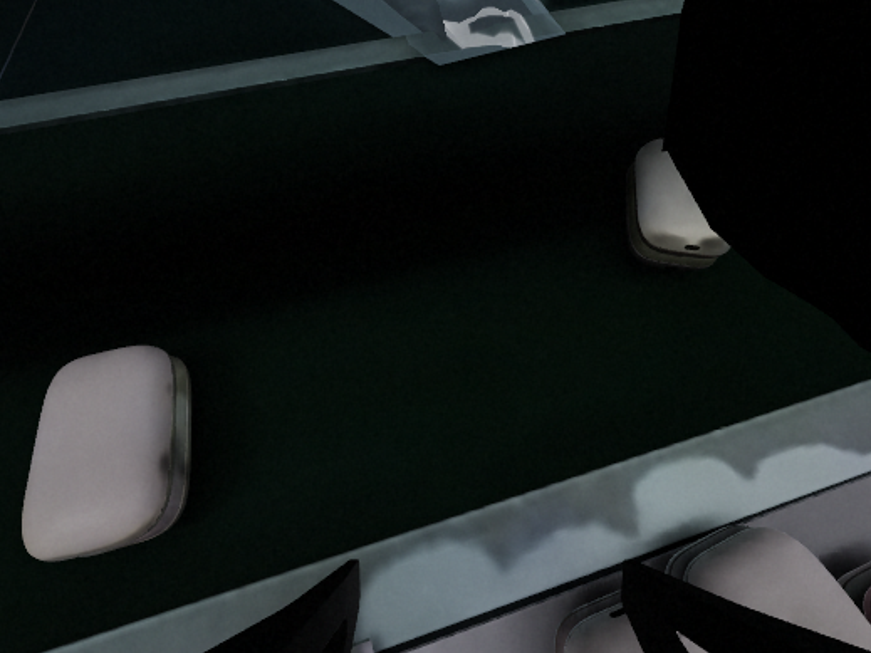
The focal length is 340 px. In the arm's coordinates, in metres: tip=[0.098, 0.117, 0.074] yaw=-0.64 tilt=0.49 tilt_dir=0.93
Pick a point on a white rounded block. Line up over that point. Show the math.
White rounded block: at (640, 249)
Going straight down, the gripper lands at: (470, 549)
Offset right in the picture ≈ 0.115 m
Offset up in the picture ≈ 0.170 m
Picture right, in the arm's axes = (cos(yaw), sin(yaw)) = (cos(-0.64), sin(-0.64)) = (0.802, -0.597)
Picture up, in the arm's axes = (-sin(yaw), cos(yaw)) = (0.597, 0.802)
Move = offset right · picture right + offset up · picture up = 0.115 · (0.802, -0.597) + 0.170 · (0.597, 0.802) = (0.194, 0.068) m
New position = tip + move = (0.098, 0.117) + (0.194, 0.068) = (0.292, 0.185) m
Length of the move = √(0.194² + 0.068²) = 0.206 m
Lined up before moving (within 0.02 m)? 0.206 ≥ 0.02, so no
